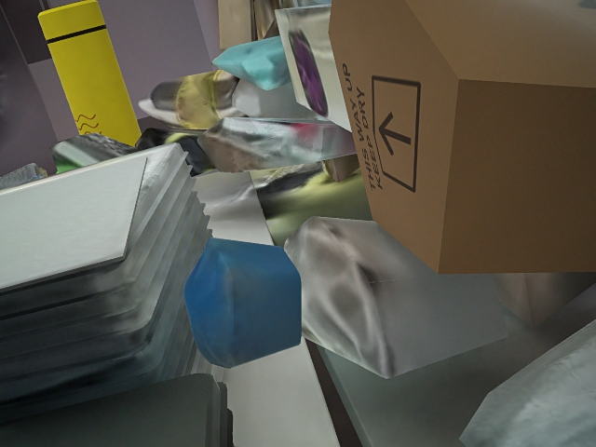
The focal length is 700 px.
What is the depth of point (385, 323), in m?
0.274
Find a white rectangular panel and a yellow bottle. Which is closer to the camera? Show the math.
White rectangular panel: at (93, 237), depth ≈ 28.2 cm
Yellow bottle: at (101, 90), depth ≈ 71.4 cm
Compare the depths: 28.2 < 71.4
Answer: white rectangular panel
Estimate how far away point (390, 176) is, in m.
0.263
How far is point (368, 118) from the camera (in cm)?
26.9
